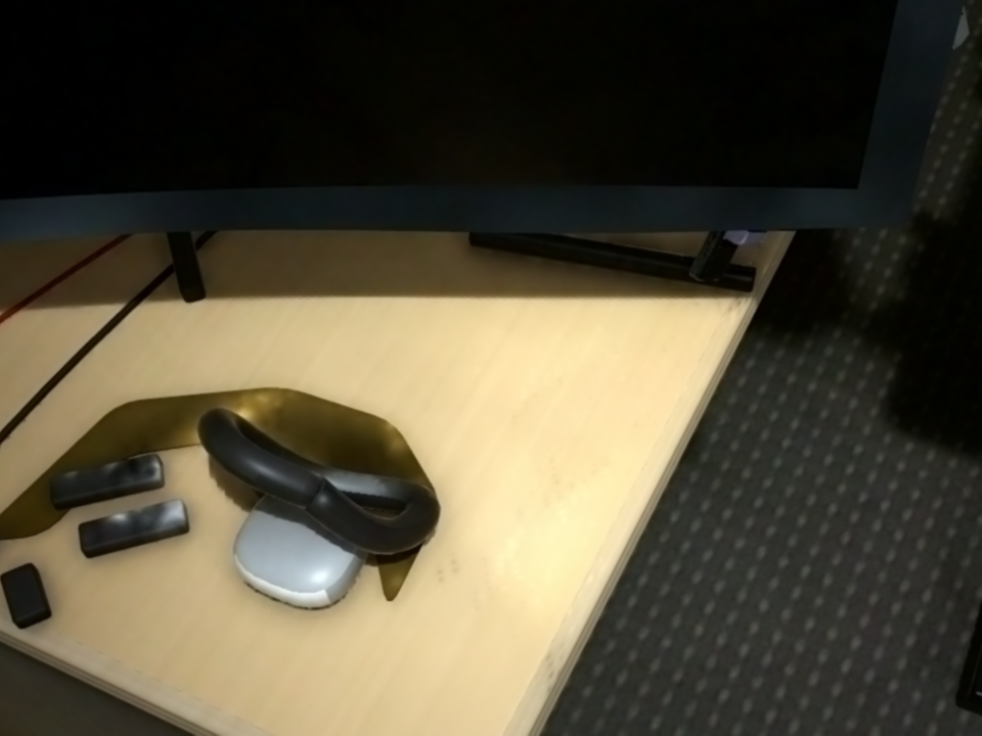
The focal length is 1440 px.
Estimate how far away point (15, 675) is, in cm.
85.0
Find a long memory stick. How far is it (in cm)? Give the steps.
Pixel: (148, 530)
Opposite edges: (80, 542), (187, 515)
Size in pixels = sqrt((187 - 80)**2 + (542 - 515)**2) = 110 px
Actual size ~ 5.0 cm
Depth = focal length * actual size / size in pixels = 1440 * 5.0 / 110 = 65.5 cm
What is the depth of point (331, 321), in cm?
76.7
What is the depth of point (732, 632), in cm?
148.6
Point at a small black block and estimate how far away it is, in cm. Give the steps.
Pixel: (24, 582)
Opposite edges: (16, 567), (34, 624)
Size in pixels = sqrt((34 - 16)**2 + (624 - 567)**2) = 60 px
Actual size ~ 2.9 cm
Depth = focal length * actual size / size in pixels = 1440 * 2.9 / 60 = 69.6 cm
